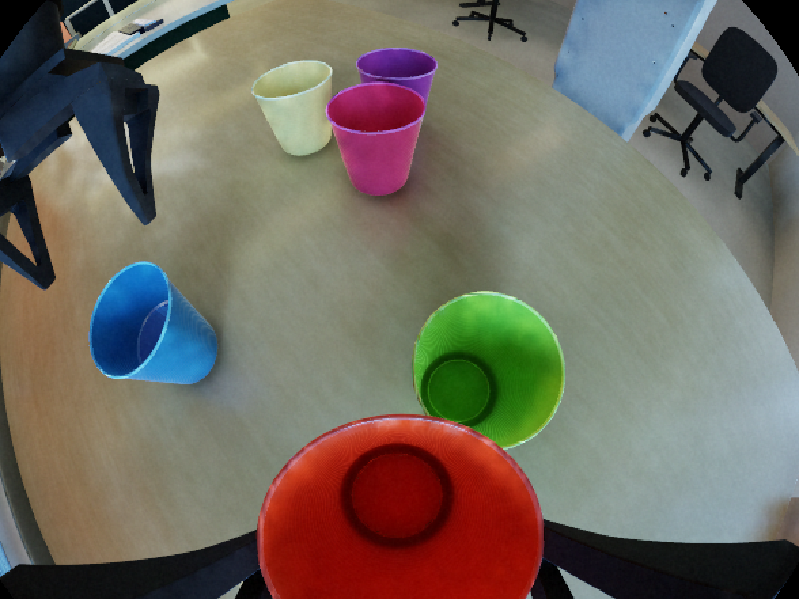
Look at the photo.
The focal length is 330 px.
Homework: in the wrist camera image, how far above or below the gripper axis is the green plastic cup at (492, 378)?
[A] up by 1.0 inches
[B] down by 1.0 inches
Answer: A
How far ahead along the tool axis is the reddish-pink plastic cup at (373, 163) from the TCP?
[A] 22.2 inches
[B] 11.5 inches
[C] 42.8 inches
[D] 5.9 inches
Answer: D
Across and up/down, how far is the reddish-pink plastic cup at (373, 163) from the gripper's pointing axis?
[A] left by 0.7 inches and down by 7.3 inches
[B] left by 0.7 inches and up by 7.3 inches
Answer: B
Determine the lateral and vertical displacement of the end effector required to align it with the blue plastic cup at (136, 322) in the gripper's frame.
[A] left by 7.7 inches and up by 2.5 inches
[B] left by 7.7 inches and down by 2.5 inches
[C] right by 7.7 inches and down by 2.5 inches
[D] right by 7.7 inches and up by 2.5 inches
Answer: A
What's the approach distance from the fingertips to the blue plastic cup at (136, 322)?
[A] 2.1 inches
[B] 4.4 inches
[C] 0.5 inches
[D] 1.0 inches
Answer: B
